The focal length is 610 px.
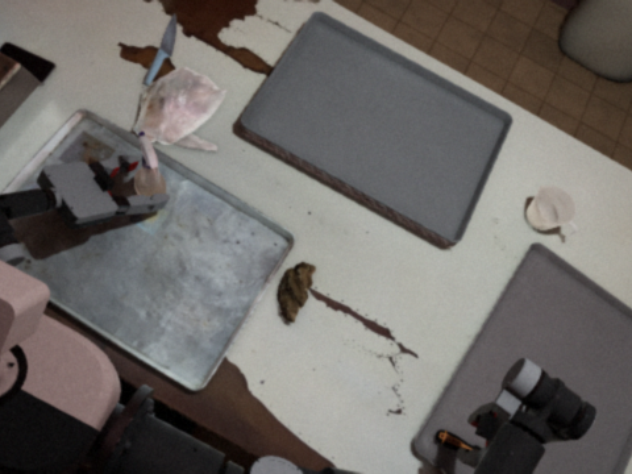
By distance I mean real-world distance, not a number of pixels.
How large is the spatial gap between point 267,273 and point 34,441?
0.821 m

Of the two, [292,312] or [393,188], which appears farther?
[393,188]

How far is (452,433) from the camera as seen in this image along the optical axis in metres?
1.426

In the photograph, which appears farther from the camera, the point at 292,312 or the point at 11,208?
the point at 292,312

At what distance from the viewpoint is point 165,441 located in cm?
81.0

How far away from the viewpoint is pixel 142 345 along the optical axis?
1.371 metres

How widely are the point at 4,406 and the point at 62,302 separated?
66.9 cm

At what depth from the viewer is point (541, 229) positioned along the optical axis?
171.1 centimetres

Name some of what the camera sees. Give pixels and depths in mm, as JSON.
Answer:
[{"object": "translucent measuring jug", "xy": [547, 207], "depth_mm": 1745}, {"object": "light blue handled knife", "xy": [169, 49], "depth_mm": 1679}, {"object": "brown crumpled cloth", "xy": [290, 304], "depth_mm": 1450}]

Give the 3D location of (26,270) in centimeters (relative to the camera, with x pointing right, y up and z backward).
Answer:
(-66.2, -7.7, -137.7)

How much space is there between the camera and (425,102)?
5.767 feet

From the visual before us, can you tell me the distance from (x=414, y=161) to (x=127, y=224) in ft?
2.529

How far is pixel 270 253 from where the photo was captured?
1.520 meters

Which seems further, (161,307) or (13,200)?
(161,307)

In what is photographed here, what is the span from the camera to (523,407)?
1073mm

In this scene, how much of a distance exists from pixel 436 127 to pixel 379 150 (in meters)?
0.193

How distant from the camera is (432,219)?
1.618 meters

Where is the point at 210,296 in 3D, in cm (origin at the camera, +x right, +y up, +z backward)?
(-25.2, -14.2, -144.6)
